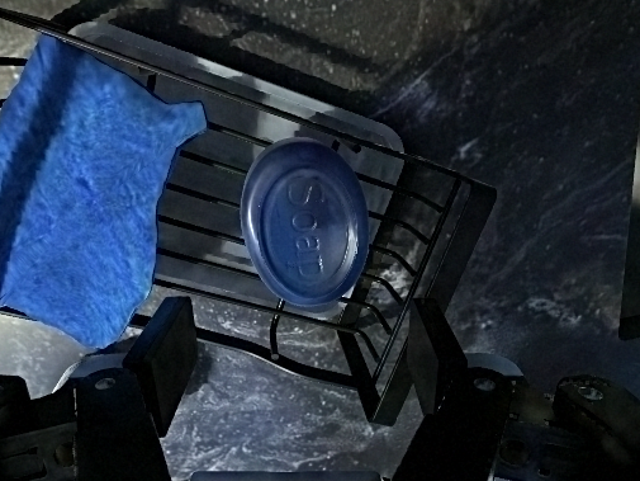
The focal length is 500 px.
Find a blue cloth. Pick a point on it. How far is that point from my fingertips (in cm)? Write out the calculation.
Where the fingertips would meet: pixel (303, 317), depth ≈ 15.1 cm
Blue cloth: pixel (95, 262), depth ≈ 19.1 cm
Ahead = object depth − fingertip depth = 19.1 − 15.1 = 4.0 cm
Right of the fingertips ≈ -8.1 cm
Down from the fingertips ≈ -1.8 cm
Distance = √(ahead² + right² + down²) = √(4.0² + (-8.1)² + (-1.8)²) = 9.2 cm
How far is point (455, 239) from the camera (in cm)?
18.6
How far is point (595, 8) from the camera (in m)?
0.25
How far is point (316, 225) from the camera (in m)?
0.21
